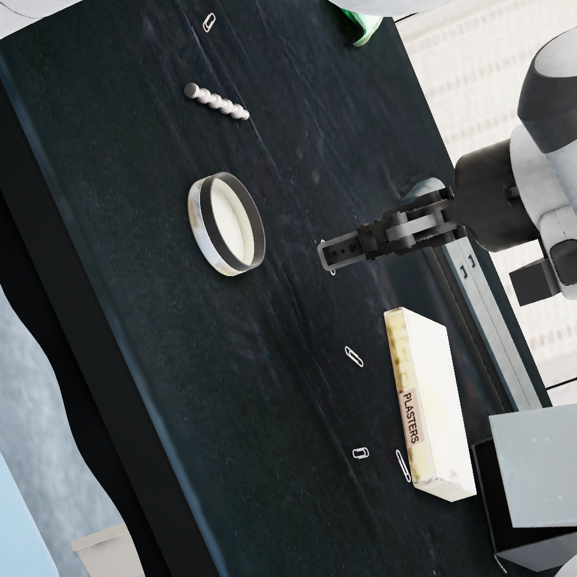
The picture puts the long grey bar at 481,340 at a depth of 1.8 m.
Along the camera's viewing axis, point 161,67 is 1.4 m out.
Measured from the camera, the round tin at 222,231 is 1.4 m away.
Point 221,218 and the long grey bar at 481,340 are 0.4 m apart.
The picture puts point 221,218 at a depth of 1.4 m.
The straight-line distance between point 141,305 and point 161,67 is 0.2 m.
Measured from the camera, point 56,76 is 1.3 m away.
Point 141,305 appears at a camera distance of 1.3 m.
